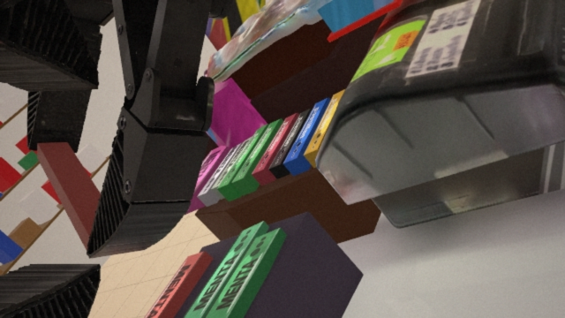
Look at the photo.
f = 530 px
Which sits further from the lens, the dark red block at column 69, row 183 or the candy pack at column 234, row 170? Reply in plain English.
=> the candy pack
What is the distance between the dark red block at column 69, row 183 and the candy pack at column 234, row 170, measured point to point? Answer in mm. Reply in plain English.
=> Just about 214 millimeters.
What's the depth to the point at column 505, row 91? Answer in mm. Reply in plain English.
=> Somewhere near 276 millimeters.
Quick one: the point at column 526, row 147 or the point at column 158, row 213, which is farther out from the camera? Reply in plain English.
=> The point at column 526, row 147, by depth.
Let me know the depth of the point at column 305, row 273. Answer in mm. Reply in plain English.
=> That's 351 millimeters.
